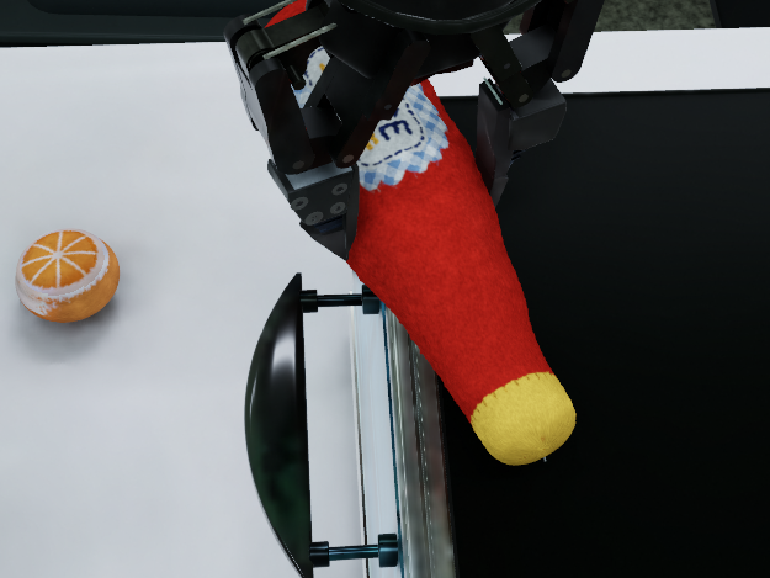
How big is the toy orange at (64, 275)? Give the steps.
True size: about 5.5 cm
Endpoints: (16, 275), (119, 275)
Apparent size = 119 - 16 = 103 px
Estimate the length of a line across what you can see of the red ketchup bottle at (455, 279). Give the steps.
True size: about 5.2 cm
Endpoints: (388, 307), (508, 258)
Apparent size = sqrt((508 - 388)^2 + (307 - 258)^2) = 130 px
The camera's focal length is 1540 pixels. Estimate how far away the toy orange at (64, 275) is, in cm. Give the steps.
Distance = focal length * true size / apparent size = 1540 * 5.5 / 103 = 82.2 cm
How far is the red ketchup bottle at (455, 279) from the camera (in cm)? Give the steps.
Distance = focal length * true size / apparent size = 1540 * 5.2 / 130 = 61.6 cm
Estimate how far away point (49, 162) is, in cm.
94.0
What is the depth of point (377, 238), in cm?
60.8
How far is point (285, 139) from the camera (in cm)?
53.6
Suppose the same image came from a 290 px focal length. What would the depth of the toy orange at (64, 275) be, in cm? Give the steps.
Distance = focal length * true size / apparent size = 290 * 5.5 / 103 = 15.5 cm
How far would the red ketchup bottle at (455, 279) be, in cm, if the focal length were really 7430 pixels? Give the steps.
Distance = focal length * true size / apparent size = 7430 * 5.2 / 130 = 297.2 cm
